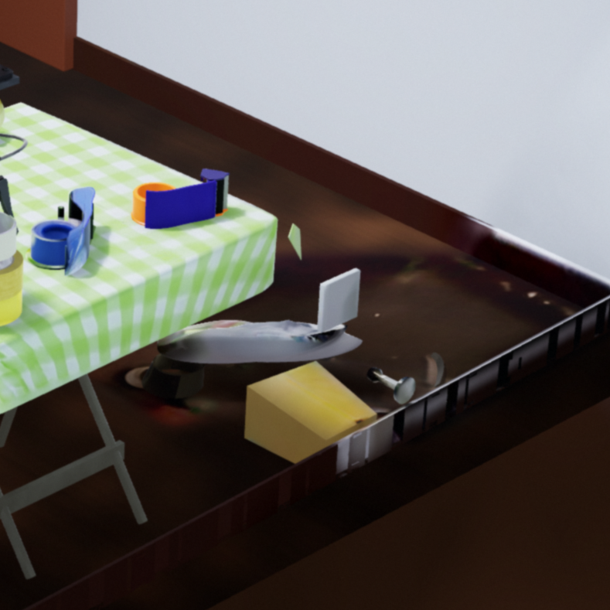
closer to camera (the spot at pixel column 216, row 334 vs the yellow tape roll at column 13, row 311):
The yellow tape roll at column 13, row 311
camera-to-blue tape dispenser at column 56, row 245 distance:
4.33 m
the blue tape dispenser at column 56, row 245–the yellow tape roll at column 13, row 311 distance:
0.18 m
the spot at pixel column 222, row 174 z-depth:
4.51 m
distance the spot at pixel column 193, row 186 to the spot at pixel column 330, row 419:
0.62 m
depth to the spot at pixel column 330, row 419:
4.91 m
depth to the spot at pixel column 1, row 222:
4.18 m
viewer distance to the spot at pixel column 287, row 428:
4.91 m
